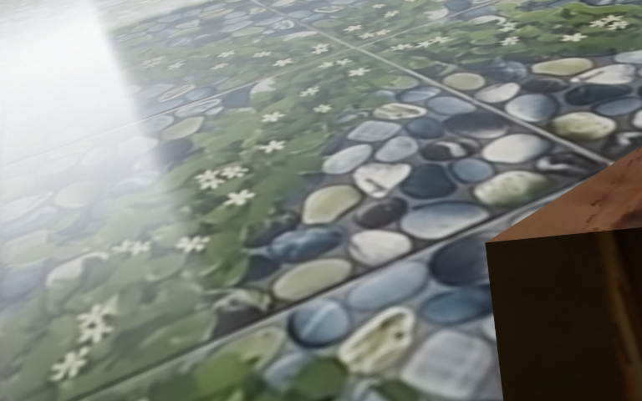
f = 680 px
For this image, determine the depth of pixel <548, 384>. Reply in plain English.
About 24.0 centimeters.
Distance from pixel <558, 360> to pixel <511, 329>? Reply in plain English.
About 2.1 centimeters, straight-line.
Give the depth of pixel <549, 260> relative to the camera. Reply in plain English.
Looks like 21.4 centimeters.
